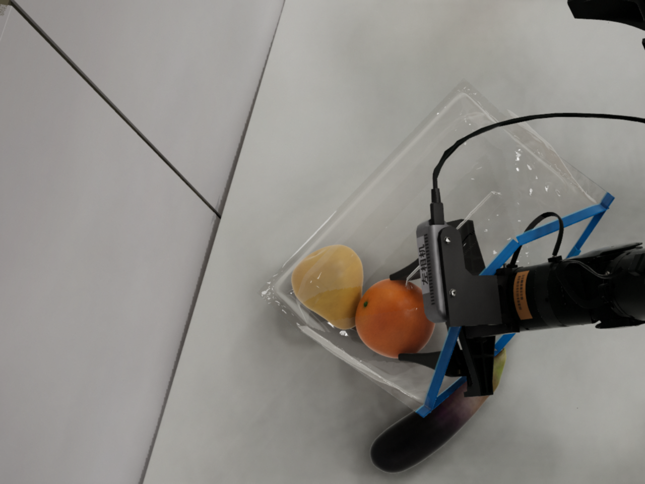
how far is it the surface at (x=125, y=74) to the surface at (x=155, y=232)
18.1 centimeters
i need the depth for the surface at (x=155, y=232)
87.3 centimeters
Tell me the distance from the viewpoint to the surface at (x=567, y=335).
94.5 centimeters
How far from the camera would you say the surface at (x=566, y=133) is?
99.4 centimeters
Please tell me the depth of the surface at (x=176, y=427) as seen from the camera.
97.5 centimeters
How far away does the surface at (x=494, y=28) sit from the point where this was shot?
103.3 centimeters
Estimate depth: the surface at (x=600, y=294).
73.5 centimeters
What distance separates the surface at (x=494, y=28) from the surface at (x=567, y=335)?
34.7 centimeters
